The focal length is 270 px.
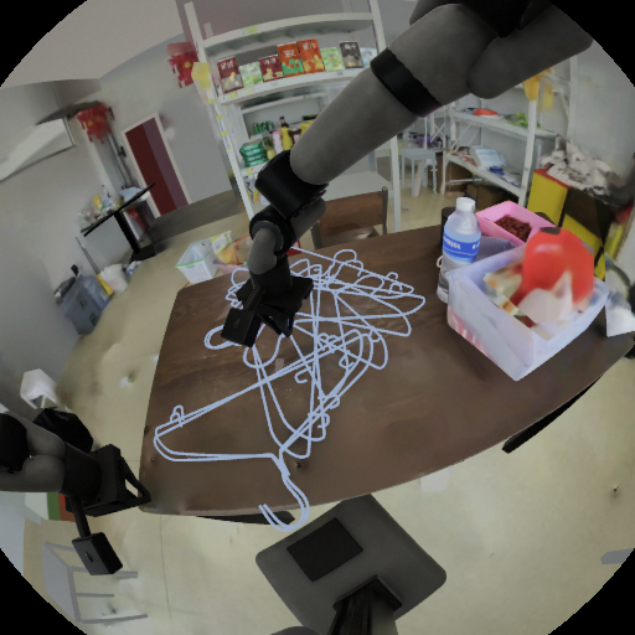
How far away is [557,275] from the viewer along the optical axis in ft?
1.115

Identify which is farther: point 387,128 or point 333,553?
point 333,553

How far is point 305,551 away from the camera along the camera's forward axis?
2.066 feet

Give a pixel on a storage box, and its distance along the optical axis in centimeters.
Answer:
(521,290), 35.9 centimeters

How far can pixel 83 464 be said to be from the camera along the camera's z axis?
0.169 m

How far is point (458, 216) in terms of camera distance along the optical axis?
0.382 metres

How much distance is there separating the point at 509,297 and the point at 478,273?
0.075 meters

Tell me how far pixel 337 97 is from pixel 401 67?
61 millimetres

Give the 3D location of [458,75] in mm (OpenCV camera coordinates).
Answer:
(92, -158, 108)

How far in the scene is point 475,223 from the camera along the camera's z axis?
375mm

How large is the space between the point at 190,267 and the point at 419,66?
2191 mm

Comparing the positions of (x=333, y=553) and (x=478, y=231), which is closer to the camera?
(x=478, y=231)

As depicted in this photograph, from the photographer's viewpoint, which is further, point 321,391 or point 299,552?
point 299,552

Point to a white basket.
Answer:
(196,268)

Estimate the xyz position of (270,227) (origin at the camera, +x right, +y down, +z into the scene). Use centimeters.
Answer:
(-5.1, -9.9, 28.3)

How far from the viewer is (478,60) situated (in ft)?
0.304

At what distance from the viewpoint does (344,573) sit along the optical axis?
1.849 ft

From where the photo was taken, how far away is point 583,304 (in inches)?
14.58

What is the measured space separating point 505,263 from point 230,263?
5.571 ft
